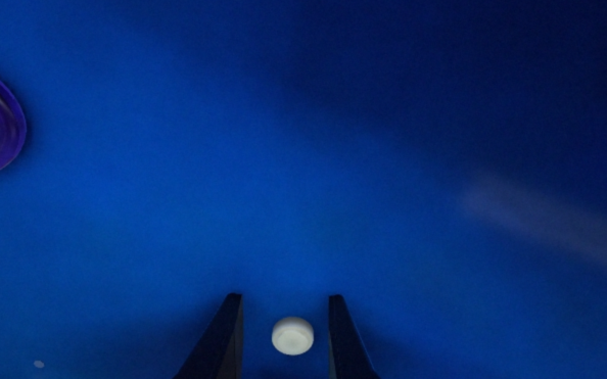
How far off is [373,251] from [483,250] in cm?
2.3

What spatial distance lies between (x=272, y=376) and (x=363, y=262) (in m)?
0.041

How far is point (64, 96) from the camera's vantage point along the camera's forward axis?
94 mm

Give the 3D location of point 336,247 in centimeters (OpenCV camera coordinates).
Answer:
(0.7, 1.2, 11.0)

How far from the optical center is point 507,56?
8.9cm

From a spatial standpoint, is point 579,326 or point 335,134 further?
point 579,326

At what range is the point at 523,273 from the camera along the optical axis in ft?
0.369

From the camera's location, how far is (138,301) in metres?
0.119

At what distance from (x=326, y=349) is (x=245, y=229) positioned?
0.038m

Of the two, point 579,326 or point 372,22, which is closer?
point 372,22

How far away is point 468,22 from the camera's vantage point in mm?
86

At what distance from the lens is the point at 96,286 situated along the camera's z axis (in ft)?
0.383

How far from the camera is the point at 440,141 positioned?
0.097m

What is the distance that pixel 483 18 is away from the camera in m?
0.086

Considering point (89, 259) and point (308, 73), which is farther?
point (89, 259)

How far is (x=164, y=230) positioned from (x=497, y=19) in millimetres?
73

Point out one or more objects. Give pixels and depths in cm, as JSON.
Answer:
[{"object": "purple carabiner clip", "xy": [2, 113], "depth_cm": 9.1}, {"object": "button battery", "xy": [285, 332], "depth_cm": 11.7}]

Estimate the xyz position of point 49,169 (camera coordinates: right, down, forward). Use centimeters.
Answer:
(-4.8, -0.4, 10.2)
